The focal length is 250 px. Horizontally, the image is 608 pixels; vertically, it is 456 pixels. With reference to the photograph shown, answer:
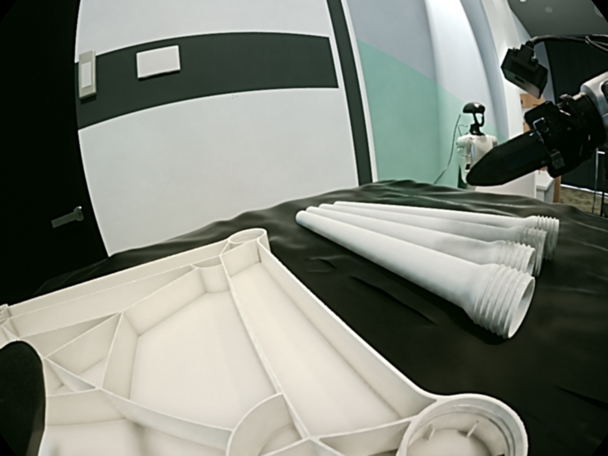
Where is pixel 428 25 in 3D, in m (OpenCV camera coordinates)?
(0.688, -1.116, 0.954)

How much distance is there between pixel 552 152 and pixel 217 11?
0.86m

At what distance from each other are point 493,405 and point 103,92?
2.804 ft

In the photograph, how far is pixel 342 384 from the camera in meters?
0.15

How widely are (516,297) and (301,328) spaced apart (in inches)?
6.90

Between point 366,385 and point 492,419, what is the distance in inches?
3.37

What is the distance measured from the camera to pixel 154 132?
0.56m

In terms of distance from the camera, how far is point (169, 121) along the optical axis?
570 millimetres

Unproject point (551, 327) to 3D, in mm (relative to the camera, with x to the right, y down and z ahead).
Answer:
(202, 81, 124)

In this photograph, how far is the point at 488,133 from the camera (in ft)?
4.70

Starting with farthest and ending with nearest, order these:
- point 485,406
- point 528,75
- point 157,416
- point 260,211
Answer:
point 260,211 → point 528,75 → point 157,416 → point 485,406

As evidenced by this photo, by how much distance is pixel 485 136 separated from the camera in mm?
1117

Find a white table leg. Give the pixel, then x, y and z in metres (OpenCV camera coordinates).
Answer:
(493, 302), at (0.135, 0.053, 0.140)

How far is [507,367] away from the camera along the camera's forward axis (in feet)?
0.38

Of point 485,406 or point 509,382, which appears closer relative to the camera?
point 485,406

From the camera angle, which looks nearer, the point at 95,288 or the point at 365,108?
the point at 95,288

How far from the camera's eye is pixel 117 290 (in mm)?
256

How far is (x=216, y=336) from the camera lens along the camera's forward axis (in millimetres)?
211
